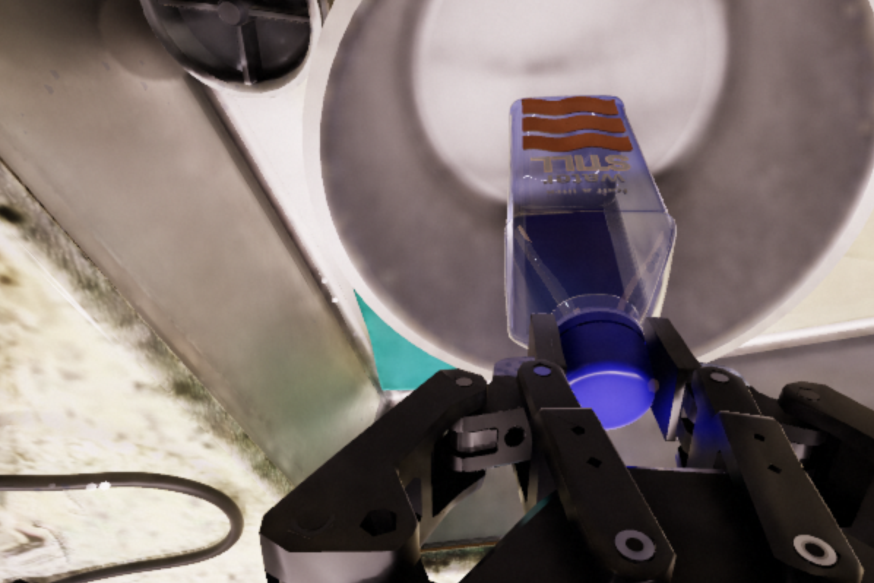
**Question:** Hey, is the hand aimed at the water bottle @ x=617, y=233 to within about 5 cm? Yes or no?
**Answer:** yes

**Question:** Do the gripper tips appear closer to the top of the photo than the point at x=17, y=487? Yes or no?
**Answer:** yes

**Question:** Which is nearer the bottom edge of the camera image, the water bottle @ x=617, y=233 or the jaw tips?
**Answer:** the jaw tips

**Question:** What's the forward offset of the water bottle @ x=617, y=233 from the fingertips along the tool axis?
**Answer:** 1.5 cm

